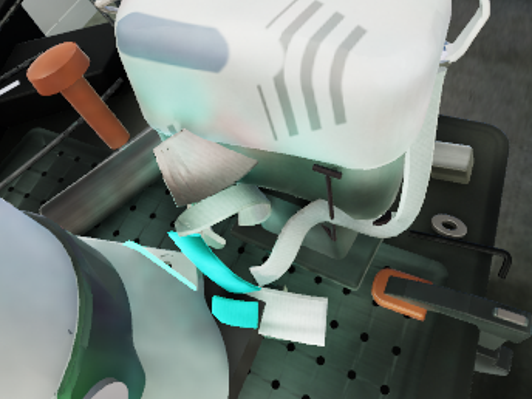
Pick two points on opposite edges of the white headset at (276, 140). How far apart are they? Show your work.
True size ≈ 16.1 cm
Edge pixels: (159, 133), (432, 150)
Size in the image = √((432 − 159)² + (150 − 133)²) = 274 px
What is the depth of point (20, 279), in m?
0.138
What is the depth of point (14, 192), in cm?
44.9
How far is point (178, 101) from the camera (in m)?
0.232
